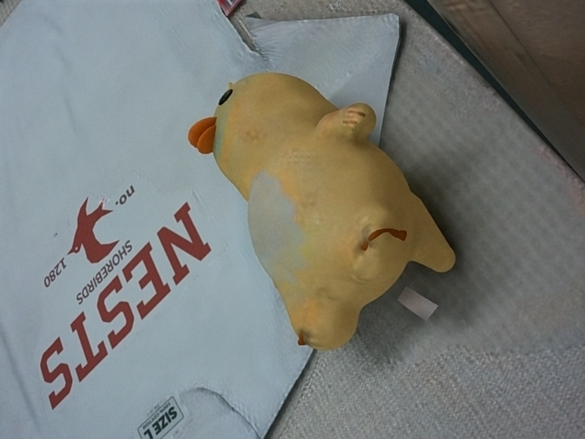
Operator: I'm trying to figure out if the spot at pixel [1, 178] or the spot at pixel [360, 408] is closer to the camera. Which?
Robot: spot at pixel [360, 408]
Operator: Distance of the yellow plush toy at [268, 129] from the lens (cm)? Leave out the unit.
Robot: 45.5
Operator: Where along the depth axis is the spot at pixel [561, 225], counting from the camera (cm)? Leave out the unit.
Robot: 41.5
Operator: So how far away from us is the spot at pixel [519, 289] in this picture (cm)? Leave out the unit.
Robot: 42.0
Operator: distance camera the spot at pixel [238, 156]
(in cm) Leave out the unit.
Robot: 46.6
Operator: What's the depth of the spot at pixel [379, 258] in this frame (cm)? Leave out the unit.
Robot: 38.5
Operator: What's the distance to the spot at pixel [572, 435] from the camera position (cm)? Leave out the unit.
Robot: 38.2
